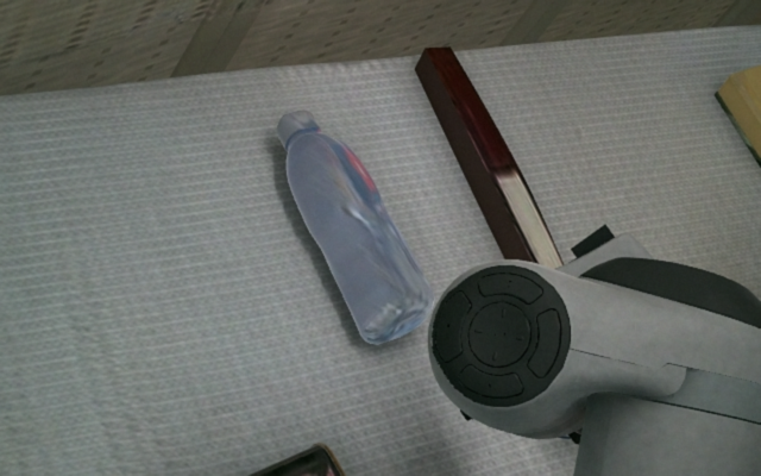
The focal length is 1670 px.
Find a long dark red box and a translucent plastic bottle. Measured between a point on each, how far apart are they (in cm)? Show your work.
Long dark red box: at (475, 154), depth ≈ 132.0 cm
Translucent plastic bottle: at (321, 180), depth ≈ 120.8 cm
Gap in the image plane ≈ 12.0 cm
Depth gap = 132.0 − 120.8 = 11.2 cm
Distance = √(gap in the image plane² + depth gap²) = √(12.0² + 11.2²) = 16.4 cm
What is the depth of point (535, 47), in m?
1.454
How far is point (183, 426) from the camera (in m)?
1.111
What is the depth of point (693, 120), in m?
1.491
